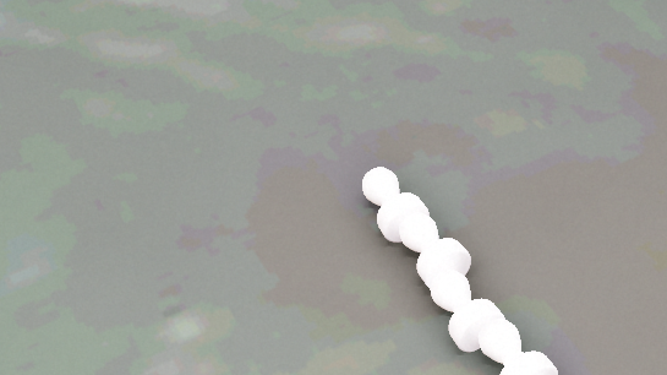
1. What's the depth to the point at (x=454, y=327) (m)? Just the number.
0.231
2. Range to the point at (x=436, y=289) (m)? Just the number.
0.238
3. I'd like the distance from the camera to the point at (x=424, y=249). I need it in m. Just the number.
0.245
4. In this image, is the point at (x=419, y=233) over 0.2 metres away from the camera?
yes
5. What distance is the point at (x=449, y=281) from the camera at (m)? Just the number.
0.237
6. Which is farther out, the point at (x=515, y=359) or the point at (x=366, y=183)?
point at (x=366, y=183)
7. Give the 3D distance separating the point at (x=454, y=327) and the point at (x=419, y=233). I need it in m. Just the number.
0.024
